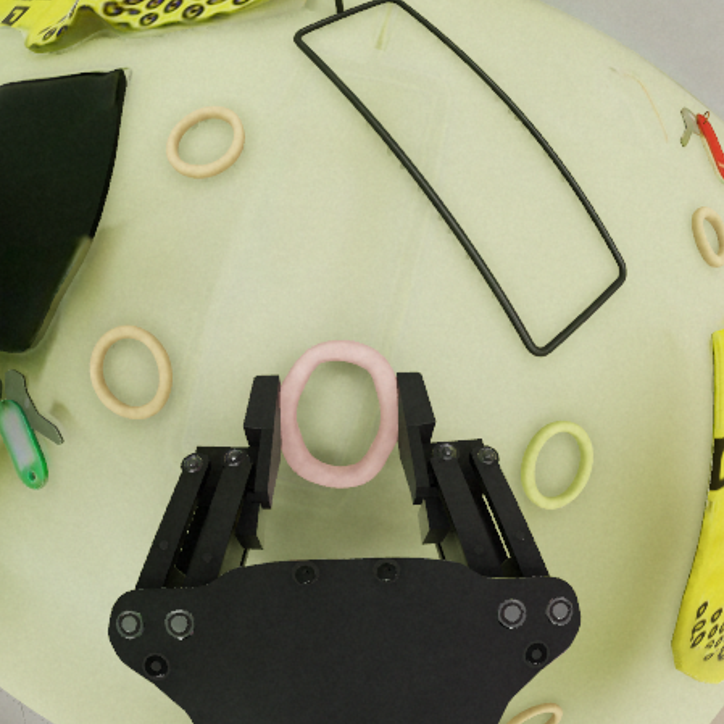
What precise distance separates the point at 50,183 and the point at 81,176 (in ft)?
0.055

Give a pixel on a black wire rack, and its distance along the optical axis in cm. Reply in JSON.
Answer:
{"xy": [532, 350], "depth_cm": 15.5}

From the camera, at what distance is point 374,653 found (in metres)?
0.054

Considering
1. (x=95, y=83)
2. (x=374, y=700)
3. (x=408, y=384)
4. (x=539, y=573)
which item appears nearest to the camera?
(x=374, y=700)

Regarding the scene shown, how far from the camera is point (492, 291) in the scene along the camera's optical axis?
0.511 feet

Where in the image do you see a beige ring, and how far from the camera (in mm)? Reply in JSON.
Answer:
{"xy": [239, 141], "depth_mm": 144}

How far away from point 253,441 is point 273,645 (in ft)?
0.180

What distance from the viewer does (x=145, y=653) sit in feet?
0.159

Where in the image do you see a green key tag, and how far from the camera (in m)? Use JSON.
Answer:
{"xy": [18, 436], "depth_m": 0.134}

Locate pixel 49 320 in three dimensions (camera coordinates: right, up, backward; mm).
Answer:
(-144, 18, -139)

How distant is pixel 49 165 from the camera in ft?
0.415

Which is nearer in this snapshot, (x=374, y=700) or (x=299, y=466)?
(x=374, y=700)

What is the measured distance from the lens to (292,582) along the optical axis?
0.207 feet

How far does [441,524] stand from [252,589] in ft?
0.140

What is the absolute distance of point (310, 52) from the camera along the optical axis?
0.149 metres

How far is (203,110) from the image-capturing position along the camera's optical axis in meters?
0.142

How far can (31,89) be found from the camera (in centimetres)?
12.3

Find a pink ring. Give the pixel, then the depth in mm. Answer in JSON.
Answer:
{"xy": [389, 421], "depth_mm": 111}

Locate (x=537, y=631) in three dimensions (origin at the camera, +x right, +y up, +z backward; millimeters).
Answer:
(34, -50, -56)

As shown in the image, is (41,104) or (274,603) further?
(41,104)
